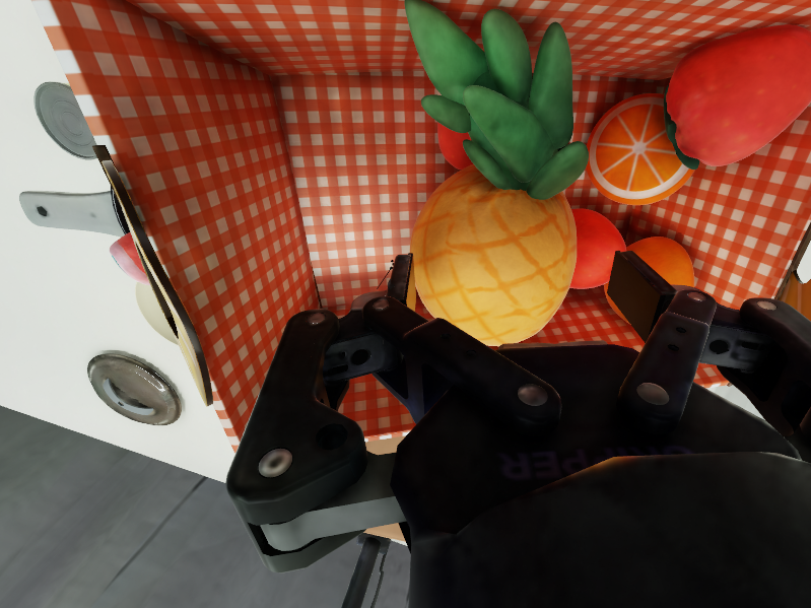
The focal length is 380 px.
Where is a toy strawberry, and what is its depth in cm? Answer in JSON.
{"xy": [752, 100], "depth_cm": 14.3}
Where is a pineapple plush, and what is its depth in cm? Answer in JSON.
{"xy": [521, 244], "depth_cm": 15.4}
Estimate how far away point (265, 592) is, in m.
0.83
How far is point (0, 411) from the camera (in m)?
1.00
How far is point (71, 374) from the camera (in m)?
0.46
